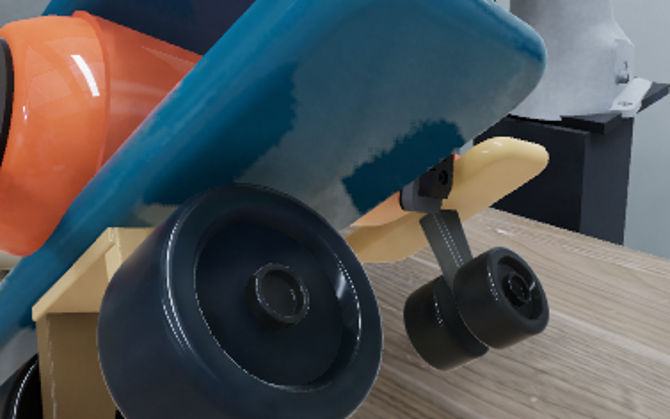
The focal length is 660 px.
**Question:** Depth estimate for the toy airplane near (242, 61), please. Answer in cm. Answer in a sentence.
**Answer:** The toy airplane near (242, 61) lies at roughly 12.9cm from the camera.

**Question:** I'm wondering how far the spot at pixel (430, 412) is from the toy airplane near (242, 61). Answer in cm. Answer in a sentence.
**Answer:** The vector from the toy airplane near (242, 61) to the spot at pixel (430, 412) has a length of 26.3cm.

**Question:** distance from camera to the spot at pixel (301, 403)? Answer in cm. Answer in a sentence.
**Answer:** In this image, the depth of the spot at pixel (301, 403) is roughly 13.8cm.

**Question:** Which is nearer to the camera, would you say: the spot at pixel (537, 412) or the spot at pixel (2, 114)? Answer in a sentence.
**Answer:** In the comparison between the spot at pixel (537, 412) and the spot at pixel (2, 114), the closer to the camera is the spot at pixel (2, 114).

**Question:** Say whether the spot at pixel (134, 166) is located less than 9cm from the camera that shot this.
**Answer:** no

